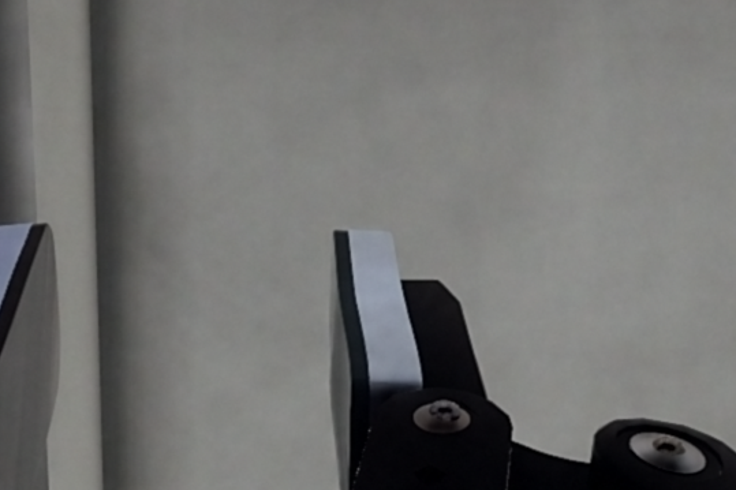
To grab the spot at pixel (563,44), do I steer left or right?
Right.
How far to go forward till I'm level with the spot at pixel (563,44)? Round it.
About 6 inches.
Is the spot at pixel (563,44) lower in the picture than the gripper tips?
No.
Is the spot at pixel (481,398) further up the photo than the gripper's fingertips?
No.
